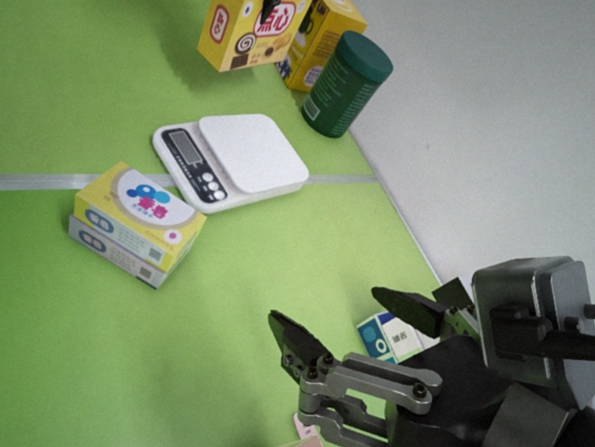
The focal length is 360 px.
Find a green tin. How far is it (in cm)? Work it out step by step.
Position in the image: (346, 88)
Edge pixels: (311, 127), (355, 70)
Apparent span = √((355 − 311)² + (127 − 70)²) = 72 px
True span ≈ 13.1 cm
Distance = focal length × true span ÷ apparent span = 360 × 13.1 ÷ 72 = 65.5 cm
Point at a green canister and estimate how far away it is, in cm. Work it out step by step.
Position in the image: (367, 66)
Edge pixels: (339, 37), (389, 74)
Apparent span = √((389 − 339)² + (74 − 37)²) = 62 px
True span ≈ 10.1 cm
Distance = focal length × true span ÷ apparent span = 360 × 10.1 ÷ 62 = 58.6 cm
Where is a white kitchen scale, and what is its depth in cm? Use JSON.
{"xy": [245, 143], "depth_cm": 50.5}
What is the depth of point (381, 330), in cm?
42.9
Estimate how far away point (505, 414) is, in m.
0.134
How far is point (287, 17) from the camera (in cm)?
51.6
